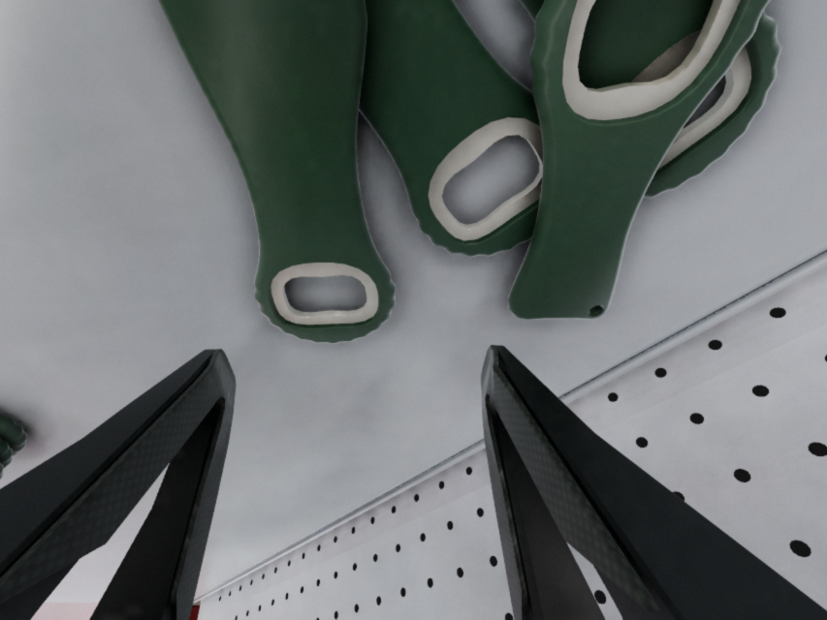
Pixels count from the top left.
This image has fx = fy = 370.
### How much further along its pointing direction must the tool tip go to reach the level of point column 477, row 359 in m?
0.047

### how far is the green bottle opener at column 296, row 181 away from the gripper tips
Report lengths in m.
0.049

### Is the gripper currently to the right of point column 477, row 359, so that it must move left?
No

### What depth would a depth sensor at the camera report for point column 387, row 73 in m?
0.078

### How far does point column 387, row 73 sit to either side of the jaws in m?
right 0.007

